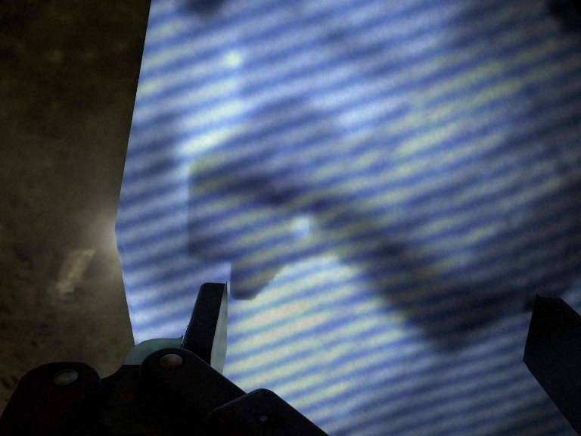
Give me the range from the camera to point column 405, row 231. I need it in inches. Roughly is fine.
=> 7in
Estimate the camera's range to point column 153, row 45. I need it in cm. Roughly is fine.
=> 16cm
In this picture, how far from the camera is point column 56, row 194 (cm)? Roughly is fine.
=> 19cm
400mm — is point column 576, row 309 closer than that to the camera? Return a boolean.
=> True
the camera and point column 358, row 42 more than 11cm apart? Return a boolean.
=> True
